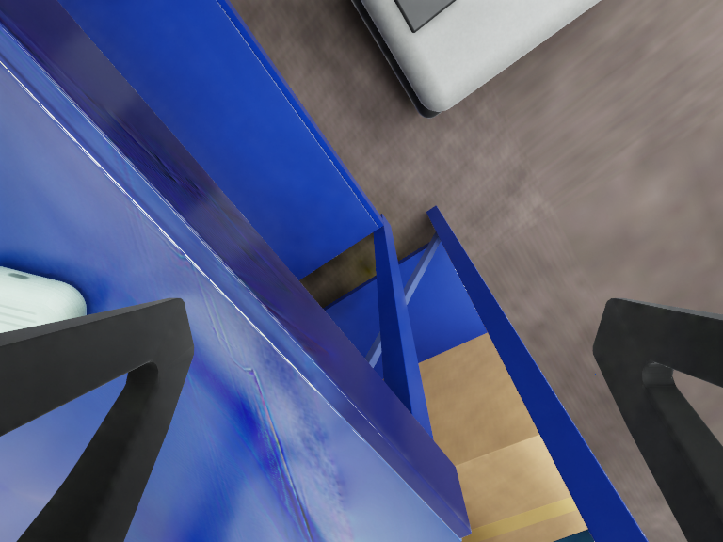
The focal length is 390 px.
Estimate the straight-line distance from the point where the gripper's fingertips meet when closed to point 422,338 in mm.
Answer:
956

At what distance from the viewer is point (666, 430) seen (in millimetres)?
66

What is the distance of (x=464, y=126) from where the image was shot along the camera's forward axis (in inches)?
34.90

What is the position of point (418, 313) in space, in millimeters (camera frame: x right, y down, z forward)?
(145, 109, 983)

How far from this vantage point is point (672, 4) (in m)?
0.79

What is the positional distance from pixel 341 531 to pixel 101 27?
0.91 metres

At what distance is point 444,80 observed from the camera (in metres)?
0.66

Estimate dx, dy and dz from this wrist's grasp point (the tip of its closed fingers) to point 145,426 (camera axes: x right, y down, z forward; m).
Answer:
(-0.045, 0.016, -0.017)

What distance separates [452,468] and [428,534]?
0.06 m

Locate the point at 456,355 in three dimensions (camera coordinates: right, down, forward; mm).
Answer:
(243, 217, 996)

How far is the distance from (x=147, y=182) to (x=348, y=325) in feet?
2.74

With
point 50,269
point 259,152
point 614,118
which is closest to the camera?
point 50,269

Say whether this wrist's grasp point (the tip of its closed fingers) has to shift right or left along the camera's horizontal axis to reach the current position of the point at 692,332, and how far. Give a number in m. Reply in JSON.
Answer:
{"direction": "right", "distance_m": 0.045}

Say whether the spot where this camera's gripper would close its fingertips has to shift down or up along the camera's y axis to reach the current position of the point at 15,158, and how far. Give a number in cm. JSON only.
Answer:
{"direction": "up", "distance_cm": 6.4}

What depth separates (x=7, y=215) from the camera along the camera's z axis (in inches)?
7.54

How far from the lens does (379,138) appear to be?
0.90 meters

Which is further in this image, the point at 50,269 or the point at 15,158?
the point at 50,269

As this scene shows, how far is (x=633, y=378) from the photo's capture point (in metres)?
0.07

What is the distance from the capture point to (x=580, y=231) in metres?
0.99

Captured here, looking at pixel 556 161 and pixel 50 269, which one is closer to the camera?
pixel 50 269

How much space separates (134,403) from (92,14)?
36.68 inches

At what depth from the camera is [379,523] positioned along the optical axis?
293mm

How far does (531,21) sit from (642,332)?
726mm

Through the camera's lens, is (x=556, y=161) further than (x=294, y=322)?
Yes

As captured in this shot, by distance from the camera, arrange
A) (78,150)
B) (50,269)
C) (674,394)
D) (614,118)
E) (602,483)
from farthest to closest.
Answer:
1. (614,118)
2. (602,483)
3. (50,269)
4. (78,150)
5. (674,394)

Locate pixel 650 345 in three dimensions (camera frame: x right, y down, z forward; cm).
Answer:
(5.2, 1.3, 6.9)

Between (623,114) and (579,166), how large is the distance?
0.14 meters
